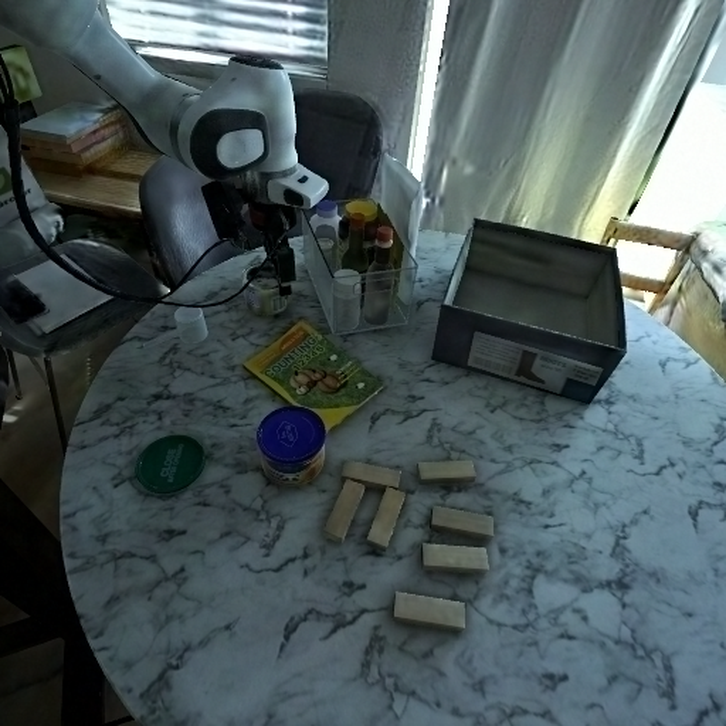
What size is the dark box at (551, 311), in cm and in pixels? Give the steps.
Actual span ≈ 28.6 cm
Edges: (448, 283), (625, 332)
Span in the image = √((625 − 448)² + (332 − 283)²) = 184 px
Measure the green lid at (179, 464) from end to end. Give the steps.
Actual span ≈ 9.0 cm
Edges: (136, 464), (205, 464)
Span in the image = 205 − 136 = 69 px
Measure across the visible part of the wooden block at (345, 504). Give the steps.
Actual span ≈ 7.7 cm
Edges: (331, 538), (356, 482)
Span in the image = √((356 − 331)² + (538 − 482)²) = 61 px
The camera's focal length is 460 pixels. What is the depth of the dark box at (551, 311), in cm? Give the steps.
Depth = focal length × actual span ÷ span in the image = 460 × 28.6 ÷ 184 = 71.5 cm
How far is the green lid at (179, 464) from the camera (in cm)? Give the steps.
Depth = focal length × actual span ÷ span in the image = 460 × 9.0 ÷ 69 = 60.0 cm
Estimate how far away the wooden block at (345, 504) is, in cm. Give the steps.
Depth = focal length × actual span ÷ span in the image = 460 × 7.7 ÷ 61 = 58.1 cm
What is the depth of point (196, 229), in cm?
130.3
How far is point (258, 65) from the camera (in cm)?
57.4
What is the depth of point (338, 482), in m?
0.611
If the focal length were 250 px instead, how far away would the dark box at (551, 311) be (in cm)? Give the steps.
Depth = focal length × actual span ÷ span in the image = 250 × 28.6 ÷ 184 = 38.9 cm
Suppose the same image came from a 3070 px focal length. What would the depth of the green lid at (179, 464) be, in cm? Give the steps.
Depth = focal length × actual span ÷ span in the image = 3070 × 9.0 ÷ 69 = 400.4 cm
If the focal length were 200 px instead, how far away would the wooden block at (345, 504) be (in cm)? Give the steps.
Depth = focal length × actual span ÷ span in the image = 200 × 7.7 ÷ 61 = 25.2 cm
